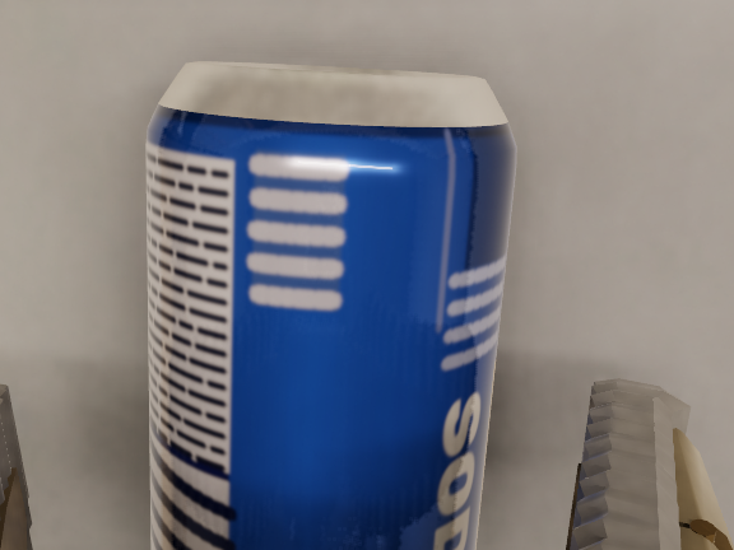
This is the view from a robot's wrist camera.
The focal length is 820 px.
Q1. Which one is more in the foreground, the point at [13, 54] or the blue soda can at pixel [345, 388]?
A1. the blue soda can at pixel [345, 388]

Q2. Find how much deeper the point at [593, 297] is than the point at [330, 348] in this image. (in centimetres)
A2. 6.8 cm

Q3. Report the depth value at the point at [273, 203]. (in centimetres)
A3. 11.8 cm

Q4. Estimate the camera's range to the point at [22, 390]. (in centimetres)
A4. 19.5 cm

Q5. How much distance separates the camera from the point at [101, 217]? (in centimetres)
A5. 18.4 cm

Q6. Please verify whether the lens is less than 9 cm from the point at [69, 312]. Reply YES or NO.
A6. NO

